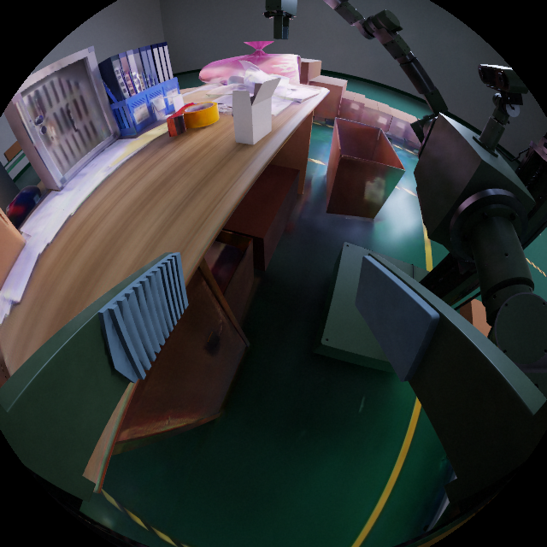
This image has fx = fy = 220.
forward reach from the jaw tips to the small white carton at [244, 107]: 15.0 inches
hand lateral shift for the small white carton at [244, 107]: left by 2.2 inches
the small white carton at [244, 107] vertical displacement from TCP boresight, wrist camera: up by 8.7 inches
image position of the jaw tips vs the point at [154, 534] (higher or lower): higher
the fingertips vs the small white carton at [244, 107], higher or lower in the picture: lower
